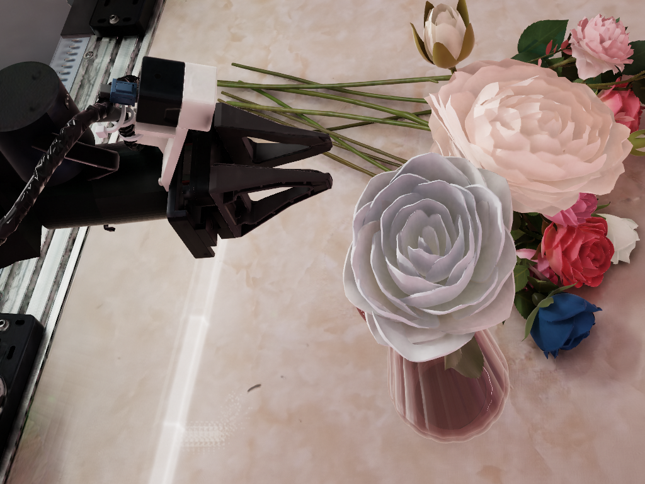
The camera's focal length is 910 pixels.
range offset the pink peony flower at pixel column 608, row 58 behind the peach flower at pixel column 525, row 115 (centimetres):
44.9
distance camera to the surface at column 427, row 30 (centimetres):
37.6
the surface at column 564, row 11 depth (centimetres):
103.0
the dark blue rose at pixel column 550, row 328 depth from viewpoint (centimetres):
78.4
